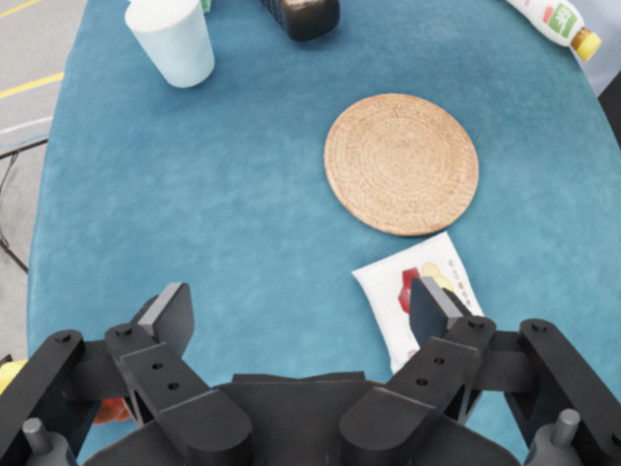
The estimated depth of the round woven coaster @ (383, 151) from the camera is 37.4 cm.
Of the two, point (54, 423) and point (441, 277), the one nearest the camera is point (54, 423).
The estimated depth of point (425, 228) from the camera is 34.8 cm.
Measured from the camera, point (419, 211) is 35.3 cm away.
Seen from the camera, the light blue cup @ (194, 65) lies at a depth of 38.5 cm.
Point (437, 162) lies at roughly 36.8 cm from the camera.
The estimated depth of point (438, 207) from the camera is 35.4 cm.
